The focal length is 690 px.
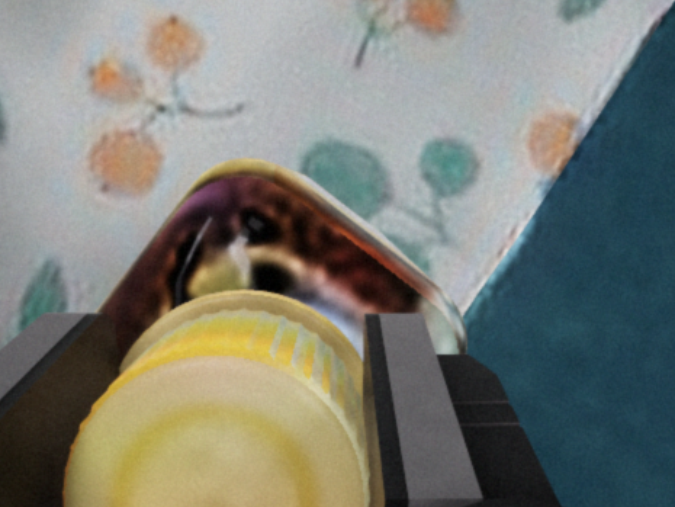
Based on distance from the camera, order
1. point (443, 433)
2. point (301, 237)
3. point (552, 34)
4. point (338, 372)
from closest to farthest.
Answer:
point (443, 433) < point (338, 372) < point (301, 237) < point (552, 34)

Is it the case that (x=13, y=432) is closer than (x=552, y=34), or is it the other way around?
(x=13, y=432)

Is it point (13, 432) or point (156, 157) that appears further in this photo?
point (156, 157)

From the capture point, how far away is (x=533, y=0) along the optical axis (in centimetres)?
25.7

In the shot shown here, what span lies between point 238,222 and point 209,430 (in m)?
0.044

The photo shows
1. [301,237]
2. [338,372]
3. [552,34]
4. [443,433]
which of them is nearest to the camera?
[443,433]

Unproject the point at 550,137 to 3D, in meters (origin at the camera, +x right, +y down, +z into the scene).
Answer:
(0.081, -0.044, 0.260)

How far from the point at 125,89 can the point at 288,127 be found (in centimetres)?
6.4

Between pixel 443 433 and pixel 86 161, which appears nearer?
pixel 443 433

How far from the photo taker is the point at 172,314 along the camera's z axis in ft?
0.280

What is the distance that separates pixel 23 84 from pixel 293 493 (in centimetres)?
24.5

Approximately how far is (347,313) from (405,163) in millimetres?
166

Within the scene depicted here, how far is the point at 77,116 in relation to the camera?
0.264 metres

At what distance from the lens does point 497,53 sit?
10.16 inches

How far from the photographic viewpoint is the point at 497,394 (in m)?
0.069

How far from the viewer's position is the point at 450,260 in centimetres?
26.3

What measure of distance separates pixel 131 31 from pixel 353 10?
0.279 feet

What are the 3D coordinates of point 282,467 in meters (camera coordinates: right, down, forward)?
(-0.005, 0.020, 0.066)

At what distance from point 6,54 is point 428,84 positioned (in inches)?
6.38

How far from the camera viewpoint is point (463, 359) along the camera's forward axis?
76 mm

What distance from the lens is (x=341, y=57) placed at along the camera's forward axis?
0.852ft

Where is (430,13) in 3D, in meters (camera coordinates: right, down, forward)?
(0.035, -0.091, 0.258)

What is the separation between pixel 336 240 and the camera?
0.107m
